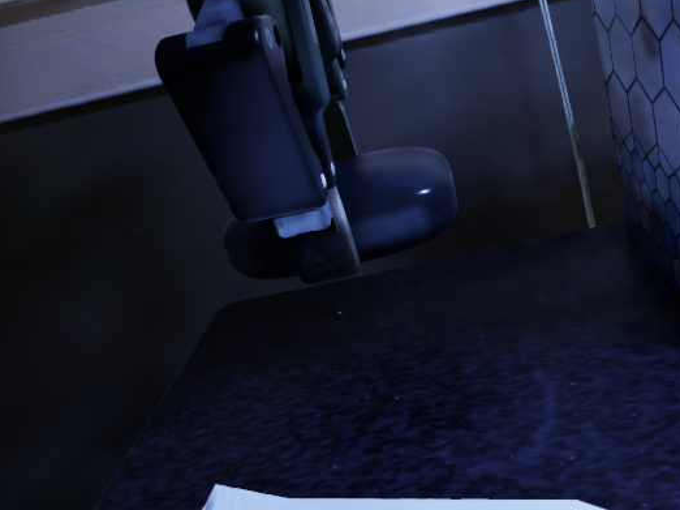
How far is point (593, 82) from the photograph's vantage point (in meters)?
0.41

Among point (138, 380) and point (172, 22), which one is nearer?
point (172, 22)

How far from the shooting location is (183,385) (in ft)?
0.99

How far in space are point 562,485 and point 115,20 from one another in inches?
14.14

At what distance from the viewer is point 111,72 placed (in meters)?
0.42

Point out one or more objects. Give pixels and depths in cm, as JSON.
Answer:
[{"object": "black computer mouse", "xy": [404, 201], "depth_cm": 24.0}]

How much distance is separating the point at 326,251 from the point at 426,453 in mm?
75

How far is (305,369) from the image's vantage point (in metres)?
0.28

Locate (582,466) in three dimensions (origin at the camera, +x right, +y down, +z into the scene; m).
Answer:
(0.067, 0.058, 0.189)

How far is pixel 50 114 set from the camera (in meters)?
0.45

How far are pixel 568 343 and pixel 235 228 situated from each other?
0.13 metres

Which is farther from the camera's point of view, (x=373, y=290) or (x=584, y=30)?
(x=584, y=30)

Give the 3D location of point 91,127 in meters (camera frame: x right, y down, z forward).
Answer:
(-0.156, -0.082, 0.453)

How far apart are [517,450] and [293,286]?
29.4 cm

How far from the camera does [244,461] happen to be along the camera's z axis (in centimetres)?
23.8

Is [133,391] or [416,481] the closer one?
[416,481]

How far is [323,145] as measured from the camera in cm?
21.6

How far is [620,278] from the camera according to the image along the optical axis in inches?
11.02
